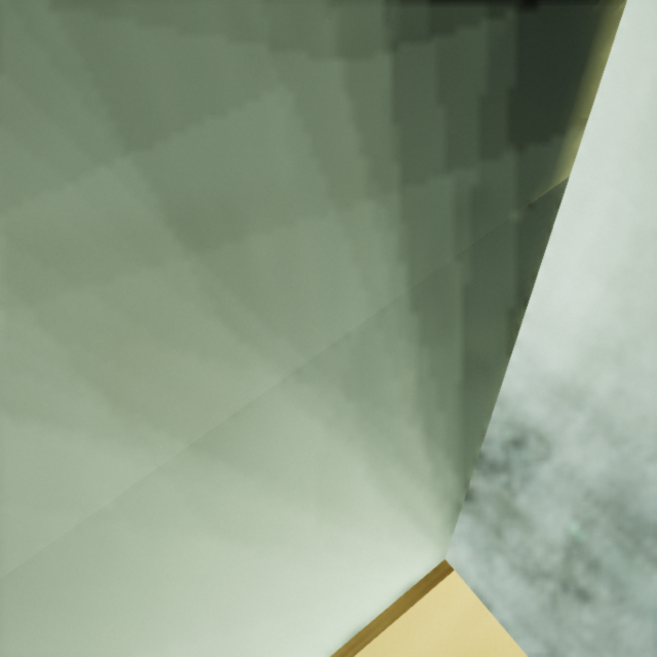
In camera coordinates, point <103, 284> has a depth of 40.3 centimeters.
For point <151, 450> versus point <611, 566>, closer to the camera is point <151, 450>.
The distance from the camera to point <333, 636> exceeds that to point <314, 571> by 60.3 centimeters.
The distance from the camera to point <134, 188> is 36.9 centimeters.
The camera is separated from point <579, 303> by 83.0 centimeters.
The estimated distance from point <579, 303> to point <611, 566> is 56.1 centimeters.
